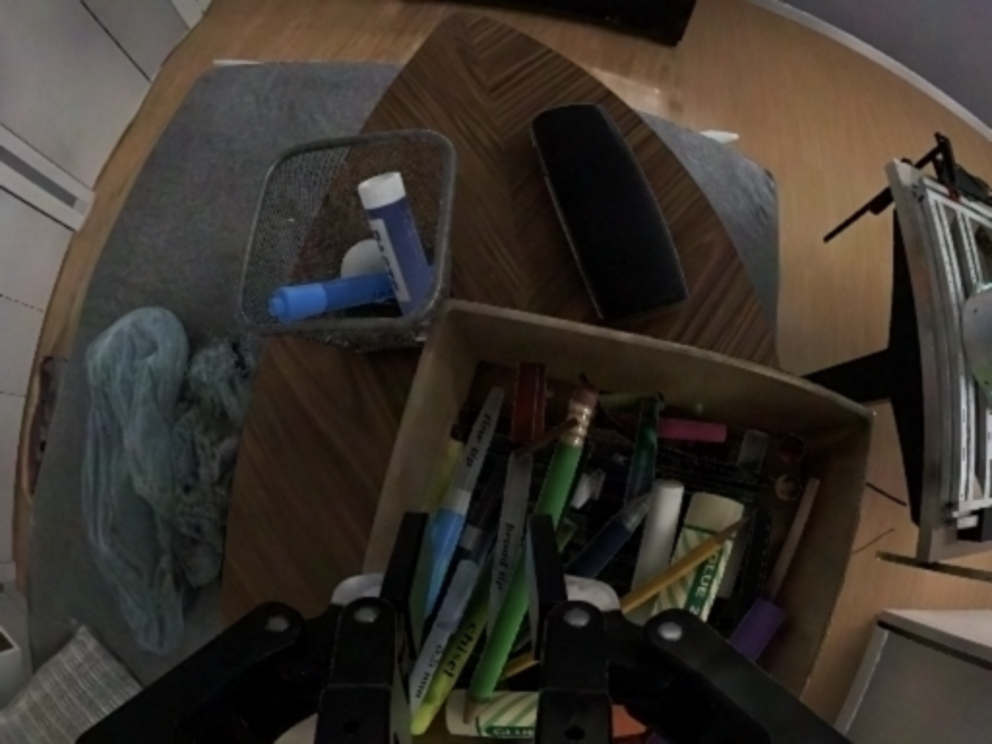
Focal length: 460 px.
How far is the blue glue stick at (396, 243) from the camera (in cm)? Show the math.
Actual size ≈ 2.1 cm
Endpoints: (379, 249), (418, 236)
Size in pixels = √((418 − 379)² + (249 − 236)²) = 41 px
Distance from the camera = focal length × actual size / size in pixels = 460 × 2.1 / 41 = 23.6 cm
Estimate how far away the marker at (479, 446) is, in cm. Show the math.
Actual size ≈ 6.7 cm
Endpoints: (452, 511), (503, 390)
Size in pixels = √((503 − 452)² + (511 − 390)²) = 131 px
Distance from the camera = focal length × actual size / size in pixels = 460 × 6.7 / 131 = 23.5 cm
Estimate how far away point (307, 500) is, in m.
0.28
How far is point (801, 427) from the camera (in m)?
0.22
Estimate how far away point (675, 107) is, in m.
1.35
